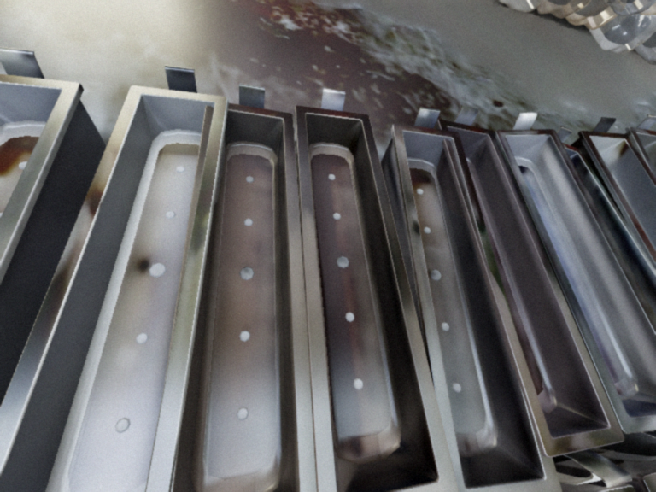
<question>Which is nearer to us in this shot, pixel x=490, y=166 or the narrow rectangular tray @ x=360, y=332? Reply in plain English.</question>
<answer>Of pixel x=490, y=166 and the narrow rectangular tray @ x=360, y=332, nearest the camera position is the narrow rectangular tray @ x=360, y=332.</answer>
<question>need distance the narrow rectangular tray @ x=360, y=332 to pixel x=76, y=371
Reply in plain English.</question>
<answer>The distance from the narrow rectangular tray @ x=360, y=332 to pixel x=76, y=371 is 7.3 centimeters.</answer>
<question>What distance is pixel x=374, y=365 from the camera at? Reply in plain English.</question>
<answer>Relative to the camera, pixel x=374, y=365 sits at a depth of 8.1 centimeters.</answer>
